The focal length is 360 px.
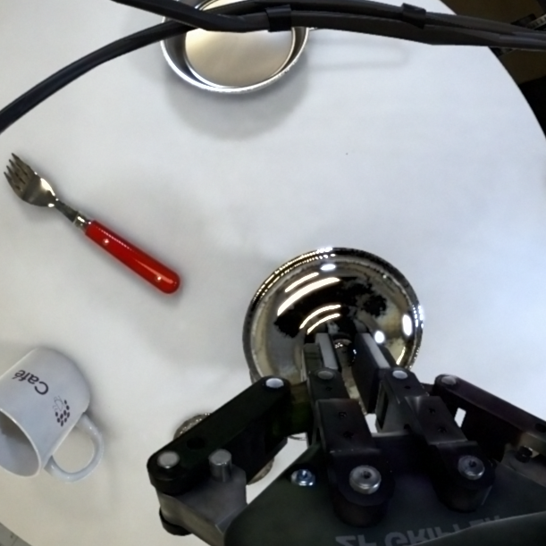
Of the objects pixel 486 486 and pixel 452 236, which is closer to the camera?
pixel 486 486

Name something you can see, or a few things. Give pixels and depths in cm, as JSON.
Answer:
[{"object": "white mug", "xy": [36, 392], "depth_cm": 23.6}, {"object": "red-handled fork", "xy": [159, 276], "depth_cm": 25.8}]

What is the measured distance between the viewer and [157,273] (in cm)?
25.8

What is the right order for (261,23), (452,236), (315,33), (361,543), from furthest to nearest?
(452,236) → (315,33) → (261,23) → (361,543)

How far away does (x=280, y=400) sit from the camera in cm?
10.8

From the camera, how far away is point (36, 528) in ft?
1.262

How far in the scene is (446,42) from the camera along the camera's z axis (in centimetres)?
7.5

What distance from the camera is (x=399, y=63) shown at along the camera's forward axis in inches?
8.90

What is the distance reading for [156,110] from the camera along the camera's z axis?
24.0cm

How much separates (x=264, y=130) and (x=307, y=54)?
0.214 feet

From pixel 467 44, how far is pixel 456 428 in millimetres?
103

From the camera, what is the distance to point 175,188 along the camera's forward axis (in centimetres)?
25.5

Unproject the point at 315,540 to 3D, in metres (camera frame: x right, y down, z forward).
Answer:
(0.009, 0.052, 0.057)

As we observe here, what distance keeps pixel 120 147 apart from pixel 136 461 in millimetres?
304

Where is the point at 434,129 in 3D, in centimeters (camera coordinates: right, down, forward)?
(11.9, -10.9, 23.8)

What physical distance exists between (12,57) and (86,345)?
276mm

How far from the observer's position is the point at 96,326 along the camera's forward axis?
0.285m

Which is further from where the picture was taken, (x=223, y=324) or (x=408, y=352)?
(x=223, y=324)
